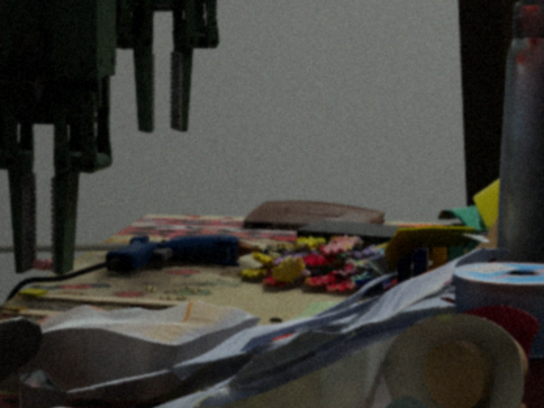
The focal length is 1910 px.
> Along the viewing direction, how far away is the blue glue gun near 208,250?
about 150cm
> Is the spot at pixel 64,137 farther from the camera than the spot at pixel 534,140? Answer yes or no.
yes
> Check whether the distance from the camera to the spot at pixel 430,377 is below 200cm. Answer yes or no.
yes
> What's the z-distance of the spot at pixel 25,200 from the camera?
about 131cm
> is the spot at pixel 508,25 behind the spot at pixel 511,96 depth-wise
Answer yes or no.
yes
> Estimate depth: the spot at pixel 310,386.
about 91cm
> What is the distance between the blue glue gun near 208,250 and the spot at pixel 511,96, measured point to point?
about 43cm
